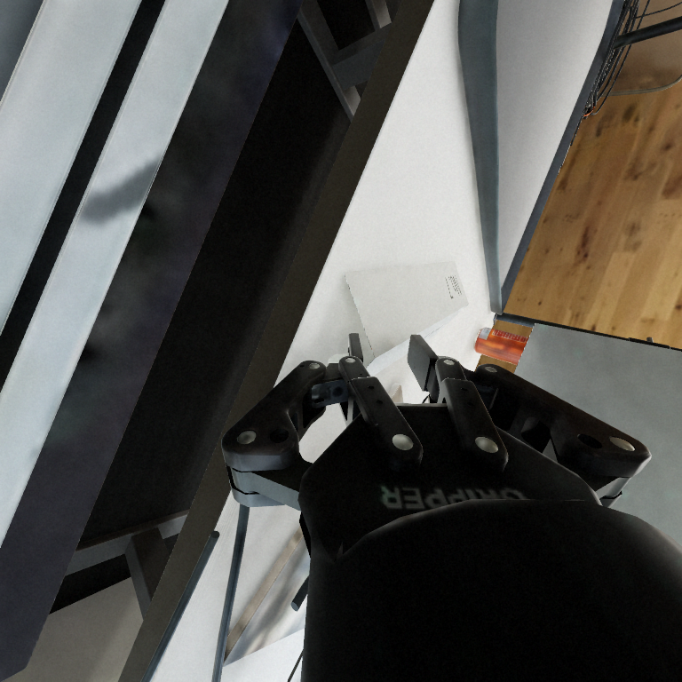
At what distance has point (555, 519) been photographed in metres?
0.034

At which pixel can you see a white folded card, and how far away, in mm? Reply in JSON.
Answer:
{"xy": [388, 308], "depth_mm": 173}

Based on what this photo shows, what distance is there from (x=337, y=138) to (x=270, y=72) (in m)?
0.781

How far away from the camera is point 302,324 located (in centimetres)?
13.7

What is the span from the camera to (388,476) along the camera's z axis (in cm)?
6.7

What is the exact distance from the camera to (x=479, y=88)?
183mm

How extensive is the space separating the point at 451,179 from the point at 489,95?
5.6 centimetres

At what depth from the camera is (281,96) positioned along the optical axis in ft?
2.556

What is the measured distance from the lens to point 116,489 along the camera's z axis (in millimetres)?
764

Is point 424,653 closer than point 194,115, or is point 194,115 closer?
point 424,653

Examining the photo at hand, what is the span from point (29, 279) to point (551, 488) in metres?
0.287

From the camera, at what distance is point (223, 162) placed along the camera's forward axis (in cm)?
33.5

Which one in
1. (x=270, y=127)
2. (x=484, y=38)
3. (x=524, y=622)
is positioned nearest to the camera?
(x=524, y=622)

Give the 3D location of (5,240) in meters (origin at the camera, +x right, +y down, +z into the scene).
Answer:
(-0.194, -0.058, 0.139)

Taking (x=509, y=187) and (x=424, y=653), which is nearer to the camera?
(x=424, y=653)

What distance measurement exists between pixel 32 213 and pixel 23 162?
26 mm

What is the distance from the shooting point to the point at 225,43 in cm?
29.9

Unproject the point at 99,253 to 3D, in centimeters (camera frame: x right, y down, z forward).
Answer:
(-16.9, -6.1, 16.9)
